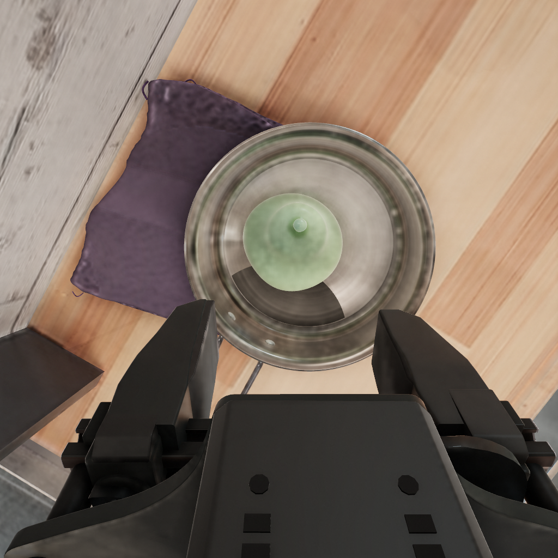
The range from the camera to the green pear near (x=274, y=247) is 140 mm.
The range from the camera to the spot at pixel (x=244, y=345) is 167 mm.
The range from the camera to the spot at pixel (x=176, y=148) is 180 mm.
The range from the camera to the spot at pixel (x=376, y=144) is 146 mm.
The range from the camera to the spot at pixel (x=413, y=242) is 165 mm.
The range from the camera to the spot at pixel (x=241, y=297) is 190 mm.
